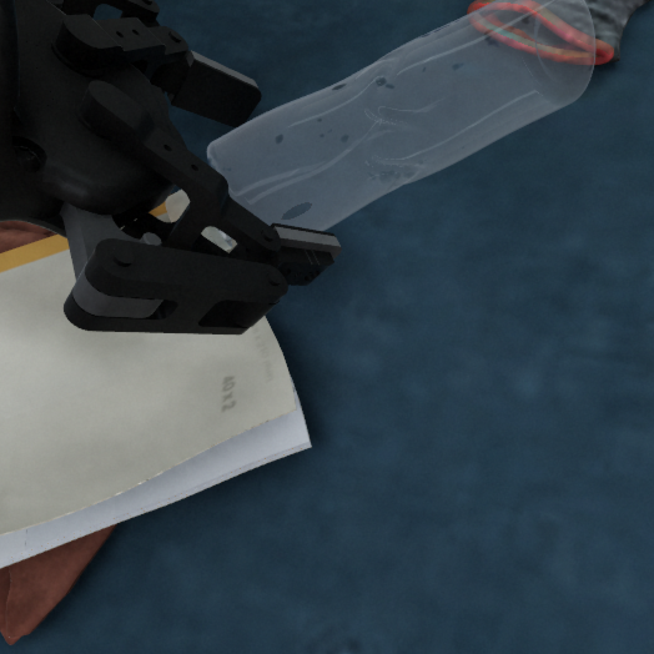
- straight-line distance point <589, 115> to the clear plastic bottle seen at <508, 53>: 7 cm
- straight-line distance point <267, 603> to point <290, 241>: 15 cm
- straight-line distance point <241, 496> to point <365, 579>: 6 cm
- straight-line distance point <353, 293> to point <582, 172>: 12 cm
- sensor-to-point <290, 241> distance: 17 cm
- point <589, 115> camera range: 23 cm
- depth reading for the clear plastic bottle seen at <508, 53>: 18 cm
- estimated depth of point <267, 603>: 19 cm
